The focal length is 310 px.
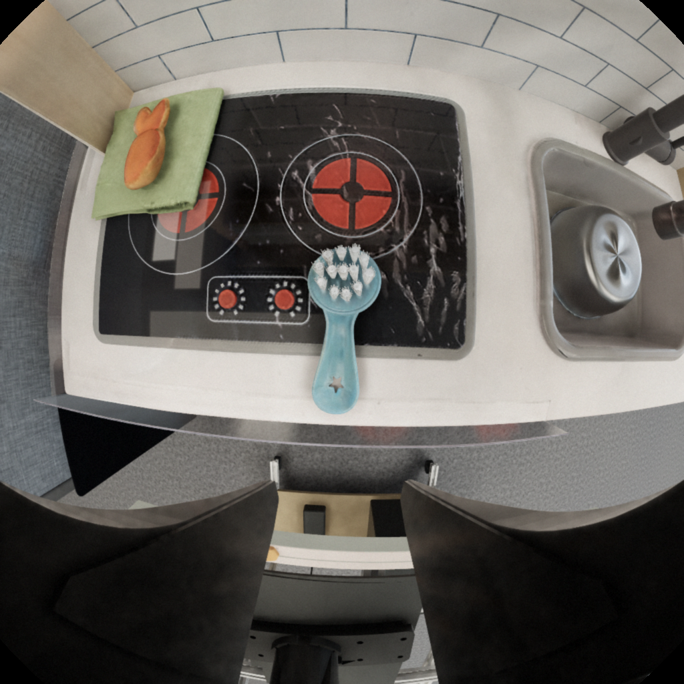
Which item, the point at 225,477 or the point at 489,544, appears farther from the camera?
the point at 225,477

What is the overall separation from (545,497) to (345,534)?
737 mm

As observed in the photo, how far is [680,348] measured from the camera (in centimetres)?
18.6

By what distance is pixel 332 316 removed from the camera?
0.562 ft

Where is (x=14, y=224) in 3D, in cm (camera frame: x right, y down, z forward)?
(-31.9, -11.5, 16.6)

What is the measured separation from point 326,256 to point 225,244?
7.3cm

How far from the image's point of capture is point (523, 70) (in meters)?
0.15

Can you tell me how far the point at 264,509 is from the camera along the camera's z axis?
8.3 cm

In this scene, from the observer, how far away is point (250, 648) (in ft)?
0.63

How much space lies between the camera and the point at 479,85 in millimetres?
177

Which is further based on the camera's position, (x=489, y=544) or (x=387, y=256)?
(x=387, y=256)

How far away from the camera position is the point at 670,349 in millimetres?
187

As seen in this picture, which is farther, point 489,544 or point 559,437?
point 559,437

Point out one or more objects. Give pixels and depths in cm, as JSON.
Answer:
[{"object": "orange toy", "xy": [143, 171], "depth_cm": 15.5}, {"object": "blue brush", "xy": [341, 272], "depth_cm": 15.6}, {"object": "silver metal bowl", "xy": [590, 233], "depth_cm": 19.8}]

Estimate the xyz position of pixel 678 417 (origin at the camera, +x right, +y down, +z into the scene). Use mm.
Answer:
(1647, 368, 852)

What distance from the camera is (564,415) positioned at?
196 mm

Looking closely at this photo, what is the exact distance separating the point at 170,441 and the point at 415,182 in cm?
99.8

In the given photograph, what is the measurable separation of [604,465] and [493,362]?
125.3cm
